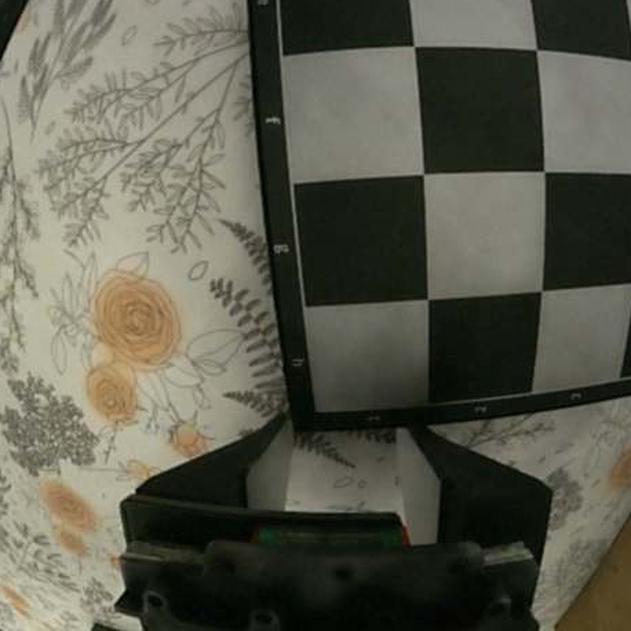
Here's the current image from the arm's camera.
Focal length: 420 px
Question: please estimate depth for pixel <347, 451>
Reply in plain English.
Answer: 16.7 cm from the camera.

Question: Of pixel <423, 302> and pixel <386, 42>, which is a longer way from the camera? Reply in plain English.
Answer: I'd go with pixel <423, 302>.

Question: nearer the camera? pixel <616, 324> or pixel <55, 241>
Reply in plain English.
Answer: Pixel <616, 324> is the nearer one.

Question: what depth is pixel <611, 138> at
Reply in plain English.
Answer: Roughly 9.6 cm from the viewpoint.

